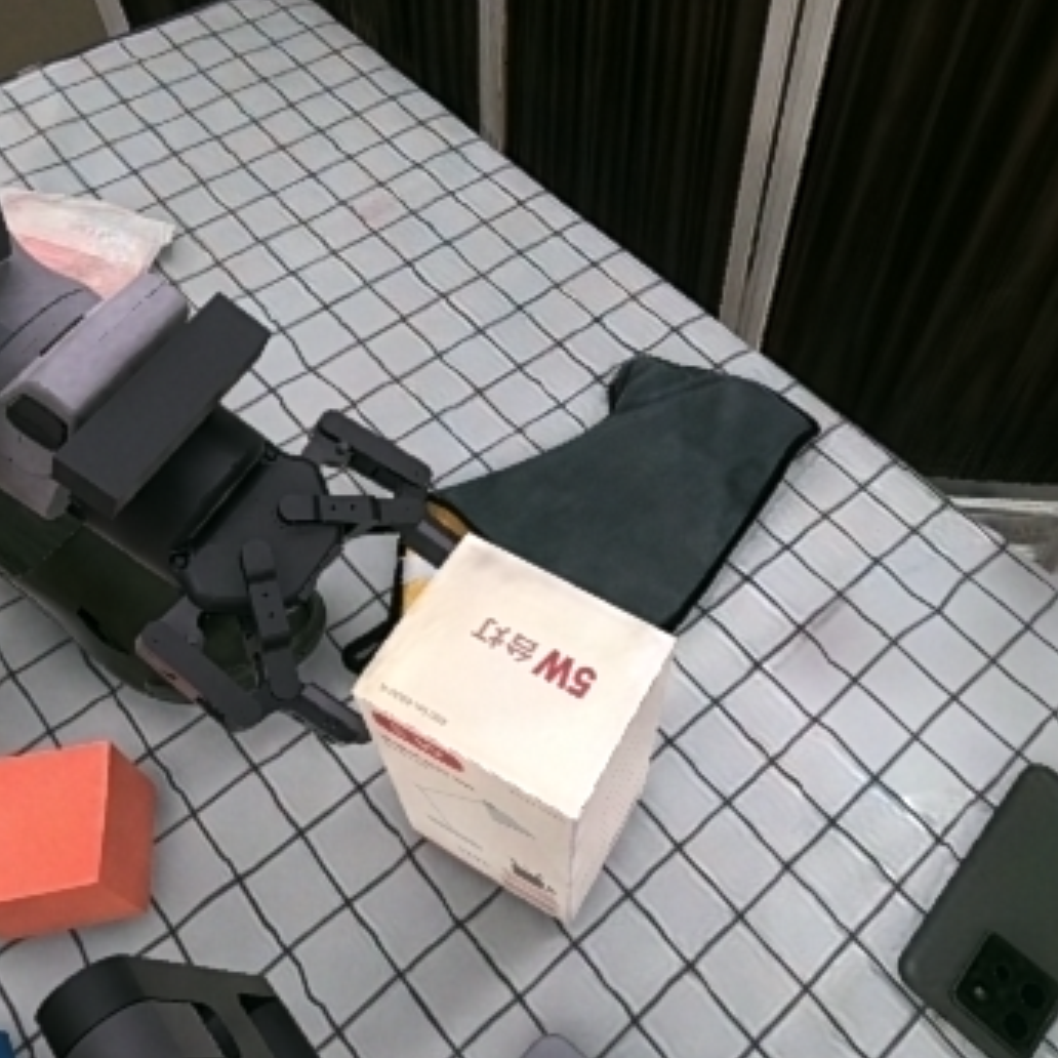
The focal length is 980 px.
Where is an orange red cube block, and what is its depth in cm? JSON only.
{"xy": [41, 847], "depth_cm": 45.7}
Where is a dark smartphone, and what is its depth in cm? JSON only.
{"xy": [1038, 933], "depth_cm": 51.6}
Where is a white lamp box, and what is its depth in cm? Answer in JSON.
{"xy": [527, 736], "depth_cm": 36.7}
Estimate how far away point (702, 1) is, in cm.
89.4
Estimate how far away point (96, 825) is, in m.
0.464
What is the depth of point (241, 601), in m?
0.420
